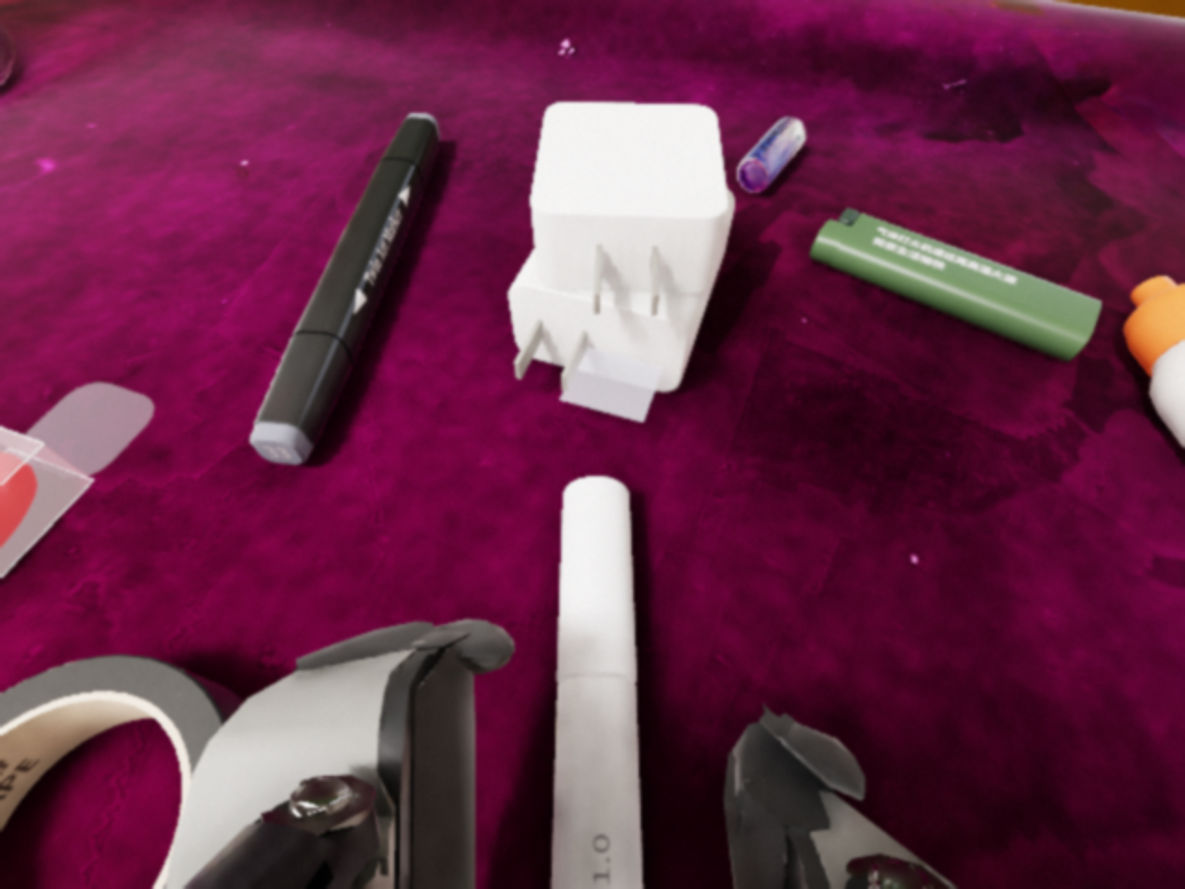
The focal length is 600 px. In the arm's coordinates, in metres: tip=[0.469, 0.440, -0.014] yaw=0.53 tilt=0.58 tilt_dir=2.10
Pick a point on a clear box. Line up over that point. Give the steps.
Clear box: at (41, 473)
Where the gripper would land: (607, 777)
Gap right in the image: about -0.130 m
Gap up in the image: about 0.060 m
Image right, in the arm's axes = (cos(yaw), sin(yaw)) = (cos(0.53), sin(0.53)) = (0.863, 0.506)
Image up, in the arm's axes = (-sin(yaw), cos(yaw)) = (-0.506, 0.863)
Move = gap right * image right + gap up * image up = -0.130 * (0.863, 0.506) + 0.060 * (-0.506, 0.863) = (-0.143, -0.014) m
Goal = tip + move = (0.469, 0.440) + (-0.143, -0.014) = (0.326, 0.426) m
Distance to move = sqrt((-0.143)^2 + (-0.014)^2) = 0.144 m
Lined up before moving (within 0.02 m)? 0.144 >= 0.02, so no
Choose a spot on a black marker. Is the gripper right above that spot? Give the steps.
Black marker: at (399, 189)
Where the gripper would land: (607, 777)
Gap right in the image: about -0.067 m
Gap up in the image: about 0.167 m
Image right, in the arm's axes = (cos(yaw), sin(yaw)) = (cos(0.53), sin(0.53)) = (0.863, 0.506)
Image up, in the arm's axes = (-sin(yaw), cos(yaw)) = (-0.506, 0.863)
Move = gap right * image right + gap up * image up = -0.067 * (0.863, 0.506) + 0.167 * (-0.506, 0.863) = (-0.142, 0.110) m
Goal = tip + move = (0.469, 0.440) + (-0.142, 0.110) = (0.327, 0.550) m
Distance to move = sqrt((-0.142)^2 + 0.110^2) = 0.180 m
Lined up (within 0.02 m)? 0.180 >= 0.02, so no
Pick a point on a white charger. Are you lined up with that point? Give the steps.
White charger: at (639, 160)
Where the gripper would land: (607, 777)
Gap right in the image: about 0.007 m
Gap up in the image: about 0.123 m
Image right, in the arm's axes = (cos(yaw), sin(yaw)) = (cos(0.53), sin(0.53)) = (0.863, 0.506)
Image up, in the arm's axes = (-sin(yaw), cos(yaw)) = (-0.506, 0.863)
Move = gap right * image right + gap up * image up = 0.007 * (0.863, 0.506) + 0.123 * (-0.506, 0.863) = (-0.056, 0.110) m
Goal = tip + move = (0.469, 0.440) + (-0.056, 0.110) = (0.413, 0.550) m
Distance to move = sqrt((-0.056)^2 + 0.110^2) = 0.123 m
Lined up (within 0.02 m)? 0.123 >= 0.02, so no
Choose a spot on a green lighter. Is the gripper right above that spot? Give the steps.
Green lighter: at (1024, 310)
Where the gripper would land: (607, 777)
Gap right in the image: about 0.118 m
Gap up in the image: about 0.115 m
Image right, in the arm's axes = (cos(yaw), sin(yaw)) = (cos(0.53), sin(0.53)) = (0.863, 0.506)
Image up, in the arm's axes = (-sin(yaw), cos(yaw)) = (-0.506, 0.863)
Move = gap right * image right + gap up * image up = 0.118 * (0.863, 0.506) + 0.115 * (-0.506, 0.863) = (0.044, 0.159) m
Goal = tip + move = (0.469, 0.440) + (0.044, 0.159) = (0.513, 0.599) m
Distance to move = sqrt(0.044^2 + 0.159^2) = 0.165 m
Lined up (within 0.02 m)? 0.165 >= 0.02, so no
